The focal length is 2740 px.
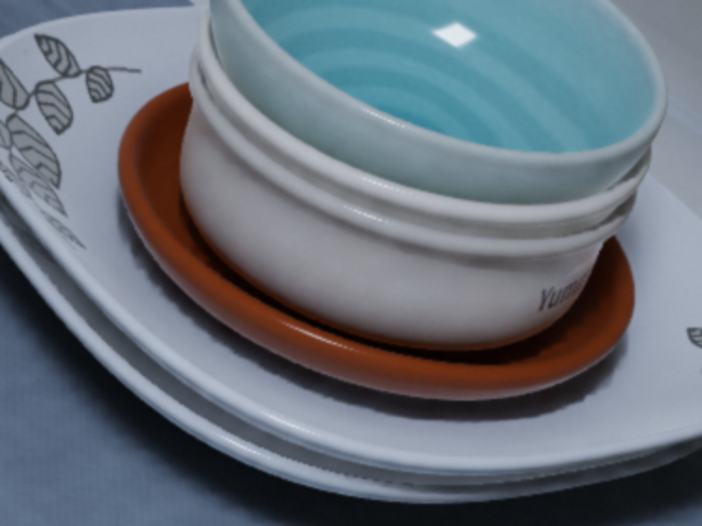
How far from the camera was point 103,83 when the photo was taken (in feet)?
2.443

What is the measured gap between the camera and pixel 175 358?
0.622 meters

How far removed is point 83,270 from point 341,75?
4.36 inches

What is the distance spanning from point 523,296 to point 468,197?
38 millimetres

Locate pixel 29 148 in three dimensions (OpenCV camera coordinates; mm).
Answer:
(-82, -29, 703)

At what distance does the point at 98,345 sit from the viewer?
638 millimetres

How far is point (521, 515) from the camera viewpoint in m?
0.691

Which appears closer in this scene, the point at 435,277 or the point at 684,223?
the point at 435,277

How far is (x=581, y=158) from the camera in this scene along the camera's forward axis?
0.647 meters

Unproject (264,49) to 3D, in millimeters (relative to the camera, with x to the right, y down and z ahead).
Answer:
(-20, -50, 644)

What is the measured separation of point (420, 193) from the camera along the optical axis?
2.105ft

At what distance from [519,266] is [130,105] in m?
0.139

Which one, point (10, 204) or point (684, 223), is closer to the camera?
point (10, 204)

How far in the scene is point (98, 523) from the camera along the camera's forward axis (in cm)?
63.2

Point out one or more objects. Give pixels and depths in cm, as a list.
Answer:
- cream bowl (392,203): 64.3 cm
- teal swirl bowl (498,105): 72.5 cm

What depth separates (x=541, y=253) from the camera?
65.9 centimetres

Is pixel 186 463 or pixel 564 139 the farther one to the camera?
pixel 564 139

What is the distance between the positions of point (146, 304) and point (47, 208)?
0.118 feet
